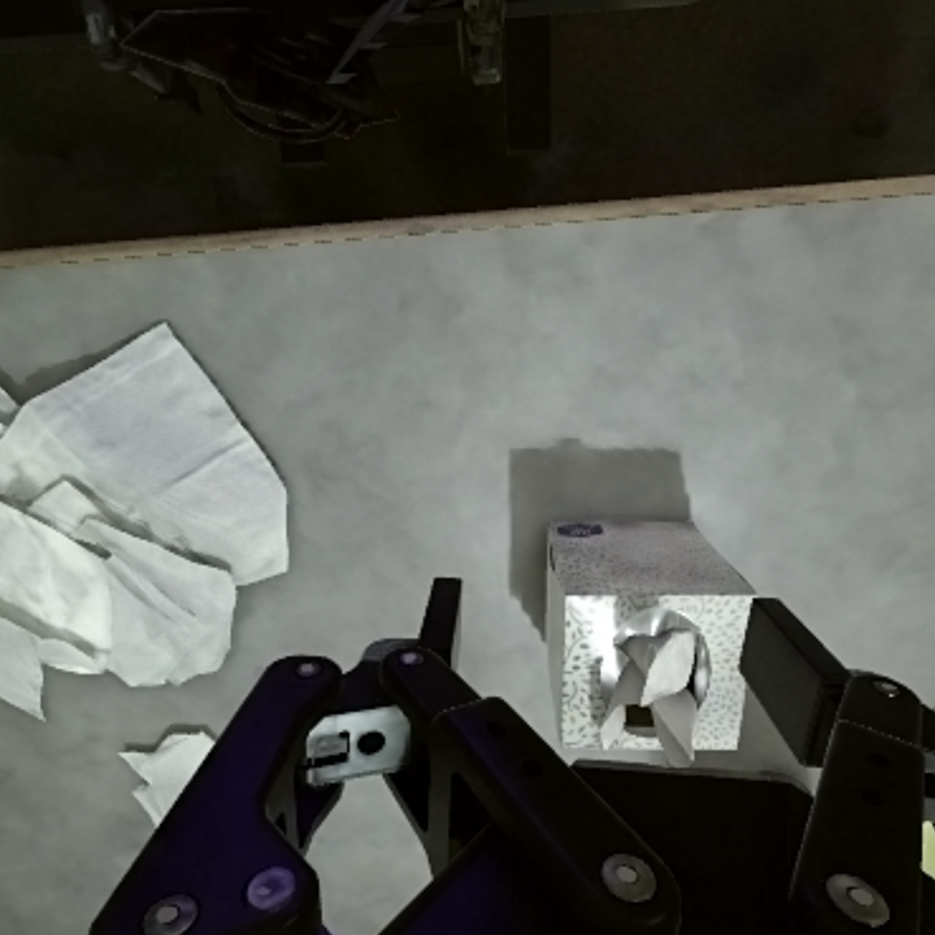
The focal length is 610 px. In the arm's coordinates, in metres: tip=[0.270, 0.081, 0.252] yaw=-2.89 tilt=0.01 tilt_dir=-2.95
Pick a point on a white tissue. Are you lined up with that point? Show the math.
White tissue: at (181, 475)
Where the gripper would land: (535, 418)
Gap right in the image ≈ -0.263 m
Gap up in the image ≈ -0.053 m
Image right, in the arm's axes = (cos(yaw), sin(yaw)) = (cos(-2.89), sin(-2.89)) = (-0.969, -0.249)
Image up, in the arm's axes = (-sin(yaw), cos(yaw)) = (0.249, -0.969)
Move = gap right × image right + gap up × image up = -0.263 × (-0.969, -0.249) + (-0.053) × (0.249, -0.969) = (0.242, 0.117) m
Goal = tip + move = (0.270, 0.081) + (0.242, 0.117) = (0.512, 0.198) m
Distance to move = √(0.242² + 0.117²) = 0.269 m
Lined up (within 0.02 m)? 0.269 ≥ 0.02, so no
